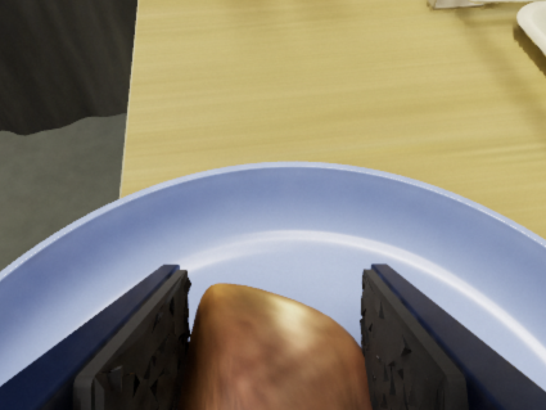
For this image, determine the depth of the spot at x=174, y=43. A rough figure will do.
About 26 cm.
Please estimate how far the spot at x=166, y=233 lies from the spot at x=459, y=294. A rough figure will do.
About 11 cm.
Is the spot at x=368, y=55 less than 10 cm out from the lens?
Nope.
